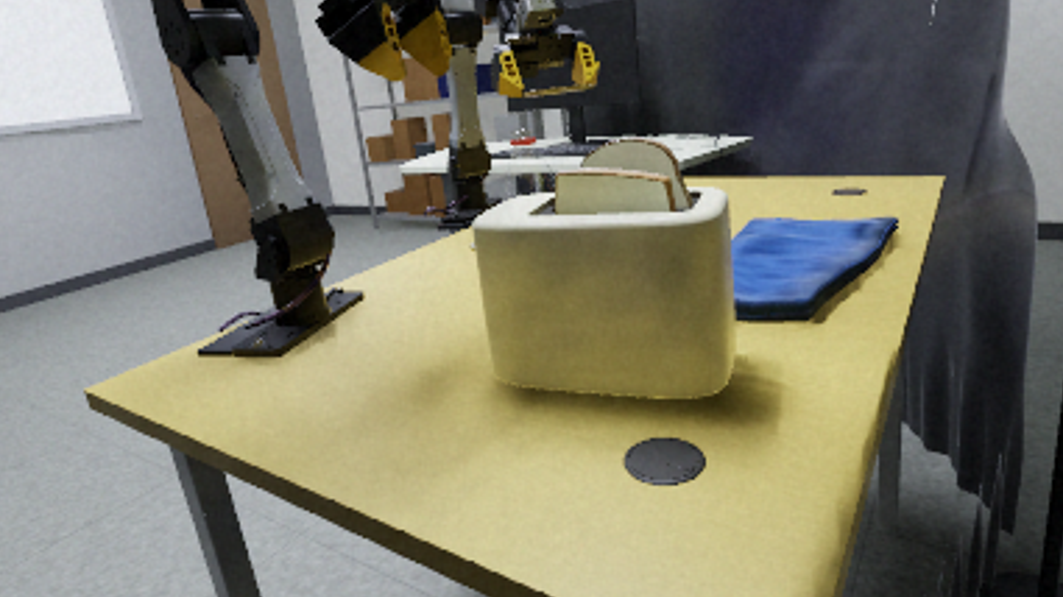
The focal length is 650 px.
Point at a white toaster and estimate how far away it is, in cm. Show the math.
Position in the image: (662, 319)
Edges: (483, 300), (733, 291)
Size in the image = √((733 − 483)² + (300 − 291)²) = 250 px
True size ≈ 21.7 cm
Depth = focal length × true size / size in the image = 650 × 21.7 / 250 = 56.4 cm
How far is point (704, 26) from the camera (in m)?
2.001
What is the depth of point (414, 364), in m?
0.701
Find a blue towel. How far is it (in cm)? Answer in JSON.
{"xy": [804, 252], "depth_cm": 82.2}
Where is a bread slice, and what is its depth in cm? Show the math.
Position in the image: (615, 196)
Edges: (555, 191), (672, 191)
Size in the image = 672 − 555 = 117 px
True size ≈ 9.8 cm
Depth = focal length × true size / size in the image = 650 × 9.8 / 117 = 54.4 cm
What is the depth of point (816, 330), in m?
0.661
